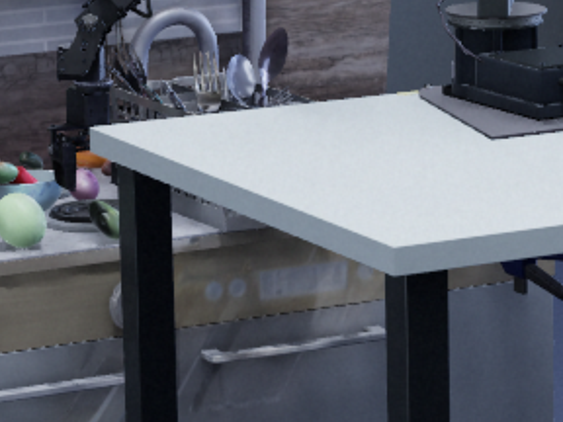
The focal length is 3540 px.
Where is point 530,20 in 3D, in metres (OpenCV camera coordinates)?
(0.248, -0.190, 3.524)

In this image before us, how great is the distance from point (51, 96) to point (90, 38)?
0.428 metres

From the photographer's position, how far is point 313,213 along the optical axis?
3.053 metres

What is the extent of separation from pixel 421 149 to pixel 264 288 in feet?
1.479

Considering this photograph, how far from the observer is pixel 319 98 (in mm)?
4157

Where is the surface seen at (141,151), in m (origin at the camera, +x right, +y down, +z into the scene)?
(-0.133, -0.057, 3.365)

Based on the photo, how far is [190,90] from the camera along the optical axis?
383.9cm

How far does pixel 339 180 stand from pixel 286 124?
285 mm

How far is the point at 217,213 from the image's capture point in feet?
12.065

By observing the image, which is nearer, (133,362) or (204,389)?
(133,362)

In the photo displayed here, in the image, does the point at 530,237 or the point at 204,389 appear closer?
the point at 530,237

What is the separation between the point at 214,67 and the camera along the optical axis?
12.416 ft

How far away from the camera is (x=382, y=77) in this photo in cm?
418.9

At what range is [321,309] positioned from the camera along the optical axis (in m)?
3.759

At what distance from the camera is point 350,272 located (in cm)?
376.7

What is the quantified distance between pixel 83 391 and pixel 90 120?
0.925 ft
